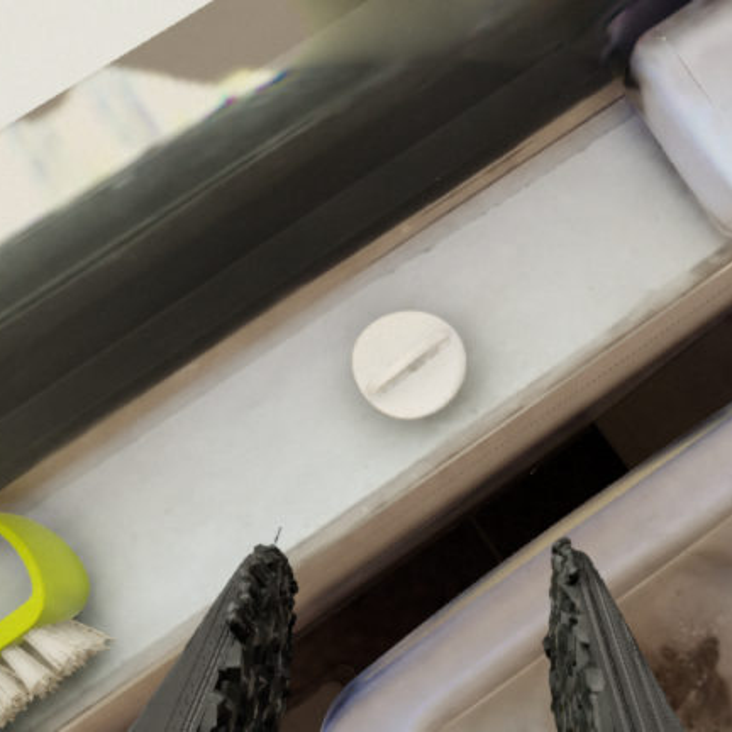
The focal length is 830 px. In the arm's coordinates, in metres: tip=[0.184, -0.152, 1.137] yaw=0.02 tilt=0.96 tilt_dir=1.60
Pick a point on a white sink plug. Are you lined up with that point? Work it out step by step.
White sink plug: pixel (410, 365)
Going straight down, the gripper lands at: (453, 533)
Gap right in the picture: about -0.005 m
Gap up in the picture: about 0.042 m
Picture right, in the arm's axes = (cos(yaw), sin(yaw)) = (cos(0.02), sin(0.02)) = (1.000, 0.020)
Picture up, in the arm's axes = (-sin(yaw), cos(yaw)) = (-0.020, 1.000)
Move = gap right * picture right + gap up * picture up = -0.005 * (1.000, 0.020) + 0.042 * (-0.020, 1.000) = (-0.006, 0.042) m
Goal = tip + move = (0.184, -0.152) + (-0.006, 0.042) = (0.178, -0.110) m
Length of the move = sqrt((-0.006)^2 + 0.042^2) = 0.042 m
Lined up (within 0.02 m)? 0.042 >= 0.02, so no
